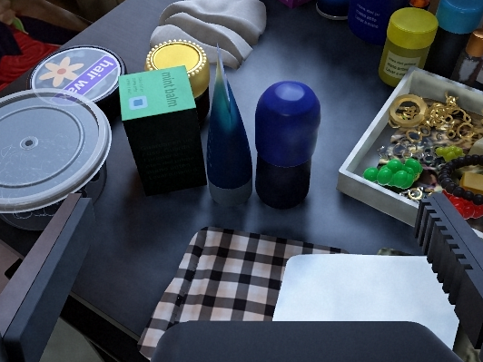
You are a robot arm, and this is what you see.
<question>For my lab report, what is the width of the small green box at [154, 140] in cm? A rough figure will do.</question>
<answer>5 cm.</answer>
<question>Give the true size of the small green box at [154, 140] along its longest axis.
A) 14 cm
B) 6 cm
C) 9 cm</question>
<answer>C</answer>
